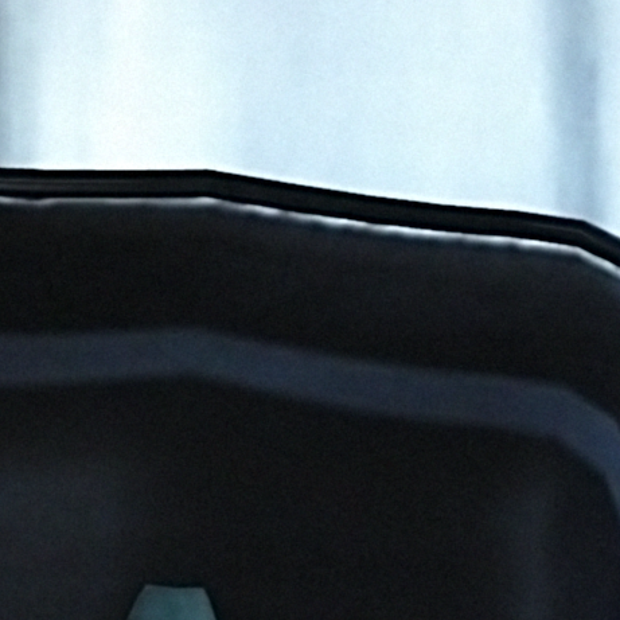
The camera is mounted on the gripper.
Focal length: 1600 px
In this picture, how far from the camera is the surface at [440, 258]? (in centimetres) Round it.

8 cm

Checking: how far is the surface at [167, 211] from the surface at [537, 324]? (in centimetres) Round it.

2 cm

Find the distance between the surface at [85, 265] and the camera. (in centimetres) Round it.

8 cm

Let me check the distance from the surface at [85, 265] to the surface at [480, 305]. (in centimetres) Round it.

2 cm

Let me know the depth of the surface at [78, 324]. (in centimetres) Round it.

8 cm

